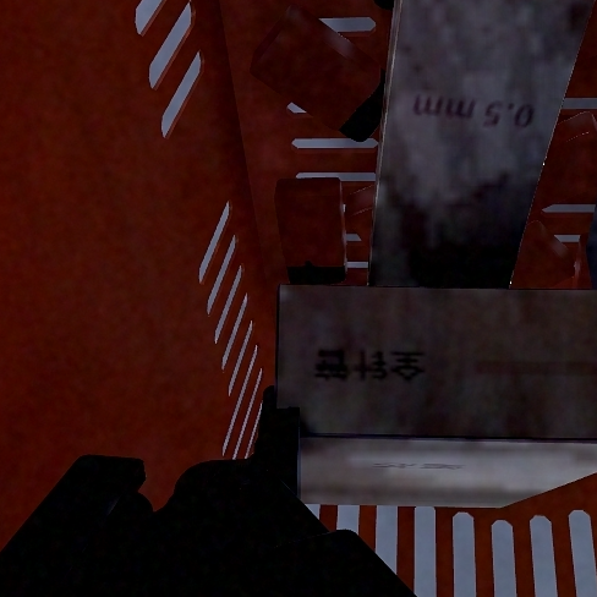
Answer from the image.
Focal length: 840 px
What is the range offset of the dark red block seen at (285,66) behind the point at (44,181)?
a. 1.0 inches
b. 3.2 inches
c. 0.6 inches
d. 1.8 inches
b.
please estimate depth for the box seen at (486,415)
a. 12.6 inches
b. 1.2 inches
c. 2.7 inches
d. 5.8 inches
d.
Figure out whether the point at (475,305) or the point at (304,267) is nearer the camera.
a. the point at (475,305)
b. the point at (304,267)
a.
Not the pixel distance, the real one: how far is the box seen at (486,415) from the point at (304,267)?
a. 12.7 inches
b. 6.6 inches
b.
Of the point at (263,522) and the point at (77,77), which has the smaller depth?
a. the point at (263,522)
b. the point at (77,77)
a.
Any idea how far the point at (414,475) is from the dark red block seen at (285,66)?
a. 4.9 inches
b. 2.8 inches
a.
depth from camera for the point at (177,11)
a. 8.6 inches
b. 15.3 inches
c. 4.9 inches
d. 27.0 inches
a.
